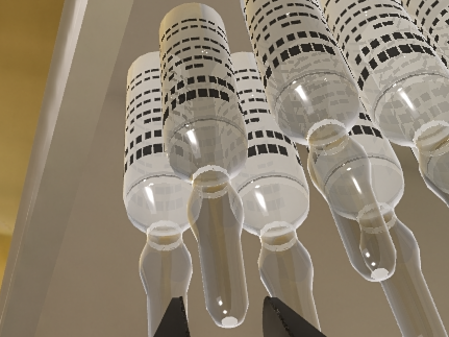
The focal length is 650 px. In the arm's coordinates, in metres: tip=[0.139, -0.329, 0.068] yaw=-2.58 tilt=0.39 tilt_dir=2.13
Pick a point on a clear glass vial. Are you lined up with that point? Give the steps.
Clear glass vial: at (216, 144)
Where the gripper would land: (204, 163)
Gap right in the picture ≈ 0.002 m
Gap up in the picture ≈ 0.008 m
Picture right, in the arm's axes = (cos(yaw), sin(yaw)) = (cos(-2.58), sin(-2.58)) = (-0.846, -0.533)
Picture up, in the arm's axes = (-sin(yaw), cos(yaw)) = (0.533, -0.846)
Move = gap right × picture right + gap up × picture up = 0.002 × (-0.846, -0.533) + 0.008 × (0.533, -0.846) = (0.003, -0.008) m
New position = tip + move = (0.139, -0.329) + (0.003, -0.008) = (0.142, -0.337) m
Distance to move = √(0.003² + (-0.008)²) = 0.009 m
Lined up (within 0.02 m)? 0.009 < 0.02, so yes
